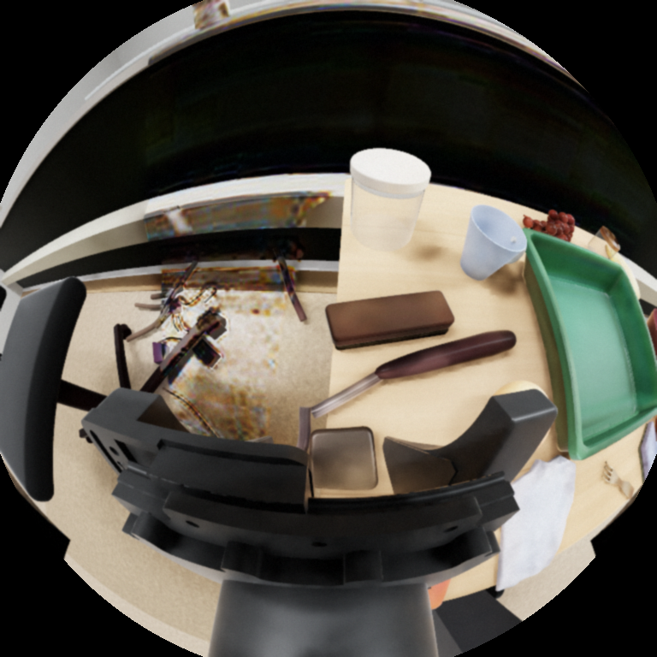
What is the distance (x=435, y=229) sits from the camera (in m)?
0.297

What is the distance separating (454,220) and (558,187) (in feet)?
1.628

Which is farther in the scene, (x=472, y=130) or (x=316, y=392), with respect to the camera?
(x=316, y=392)

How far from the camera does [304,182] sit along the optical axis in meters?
0.492

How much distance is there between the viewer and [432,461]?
75 mm

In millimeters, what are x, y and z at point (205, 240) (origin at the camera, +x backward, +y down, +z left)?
(-751, -314, 439)

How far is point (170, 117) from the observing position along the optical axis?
32.9 cm

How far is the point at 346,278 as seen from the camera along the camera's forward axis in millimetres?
265

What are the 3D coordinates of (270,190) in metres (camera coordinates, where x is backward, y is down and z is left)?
(-0.486, -0.319, 0.133)

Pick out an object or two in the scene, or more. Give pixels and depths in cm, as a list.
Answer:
- green bin [566,303]: 23.7 cm
- grey cloth [540,494]: 14.1 cm
- clear container [387,219]: 22.9 cm
- blue cup [490,248]: 19.8 cm
- dark brown block [361,315]: 21.5 cm

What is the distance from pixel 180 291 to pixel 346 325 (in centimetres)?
86.4

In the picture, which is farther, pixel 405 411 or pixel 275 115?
pixel 275 115

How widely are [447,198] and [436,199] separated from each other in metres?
0.027

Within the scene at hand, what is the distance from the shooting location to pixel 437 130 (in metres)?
0.361

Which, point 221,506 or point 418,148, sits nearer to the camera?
point 221,506

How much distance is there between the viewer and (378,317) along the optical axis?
214mm

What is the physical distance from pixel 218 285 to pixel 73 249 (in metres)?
0.745

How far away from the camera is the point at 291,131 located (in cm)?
40.7
